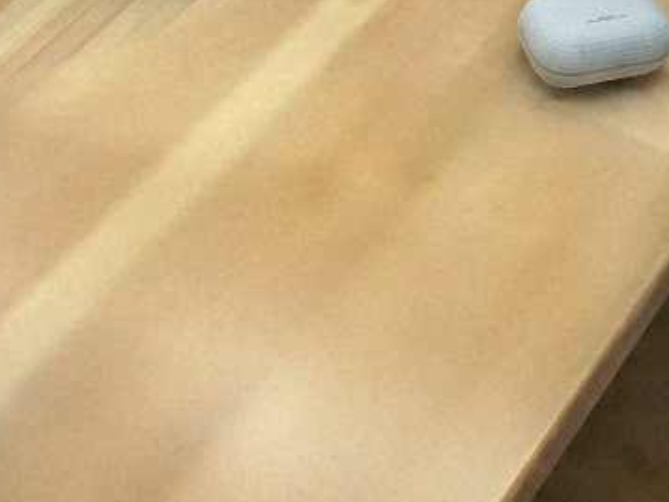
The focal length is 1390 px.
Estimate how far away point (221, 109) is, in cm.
63.3
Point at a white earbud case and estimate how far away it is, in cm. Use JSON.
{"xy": [591, 19], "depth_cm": 60.4}
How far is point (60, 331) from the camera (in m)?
0.559
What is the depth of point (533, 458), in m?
0.502
